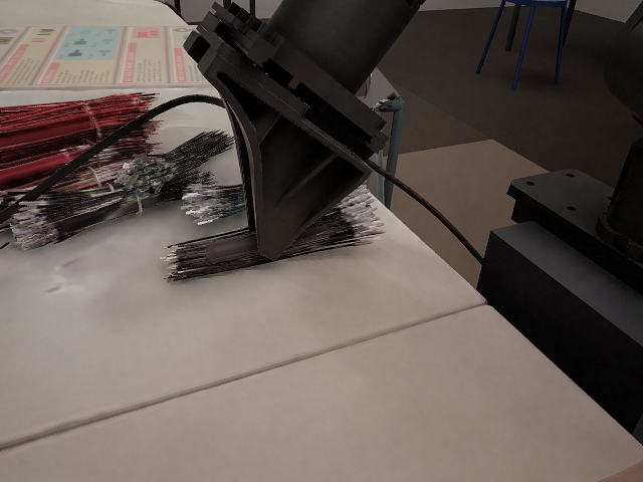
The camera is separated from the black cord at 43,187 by 341 millimeters.
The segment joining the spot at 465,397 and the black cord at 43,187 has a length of 270 millimeters.
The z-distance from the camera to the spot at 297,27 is 261 millimeters.
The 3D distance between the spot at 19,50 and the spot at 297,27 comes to 592 millimeters.
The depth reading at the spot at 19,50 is 703 millimeters.
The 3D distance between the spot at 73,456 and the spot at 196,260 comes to 125 millimeters.
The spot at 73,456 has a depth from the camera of 225 millimeters.
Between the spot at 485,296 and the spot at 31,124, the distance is 346 millimeters.
